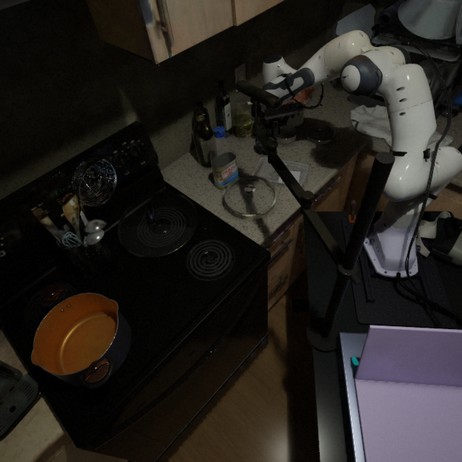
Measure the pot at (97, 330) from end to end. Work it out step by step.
Actual size ~ 25.2 cm
Endpoints: (38, 326), (129, 351)
Apparent size = sqrt((129 - 38)**2 + (351 - 326)**2) = 94 px
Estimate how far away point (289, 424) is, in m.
1.60
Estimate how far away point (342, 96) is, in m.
1.78
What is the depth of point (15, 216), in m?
1.01
